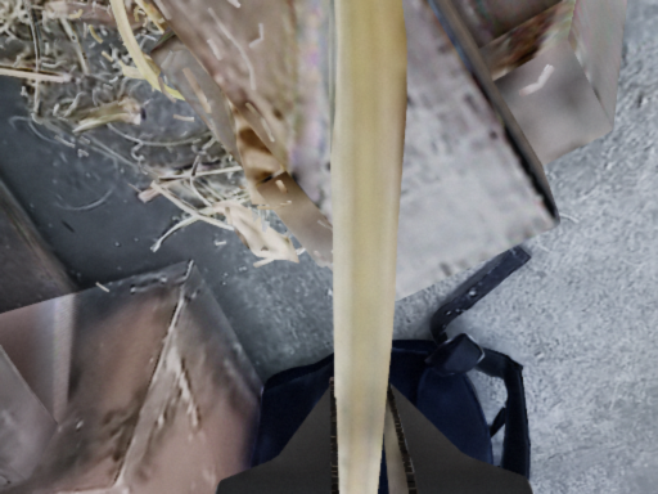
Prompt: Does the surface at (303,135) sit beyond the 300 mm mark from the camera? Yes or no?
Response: No

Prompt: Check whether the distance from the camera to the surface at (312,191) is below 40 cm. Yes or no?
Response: Yes

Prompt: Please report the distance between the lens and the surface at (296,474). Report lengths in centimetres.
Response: Roughly 7.3 cm

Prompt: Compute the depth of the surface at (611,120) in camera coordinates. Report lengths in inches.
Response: Roughly 8.1 in

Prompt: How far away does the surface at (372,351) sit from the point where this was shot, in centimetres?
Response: Roughly 9.2 cm

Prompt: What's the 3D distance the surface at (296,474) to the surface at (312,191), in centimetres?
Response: Roughly 12.3 cm

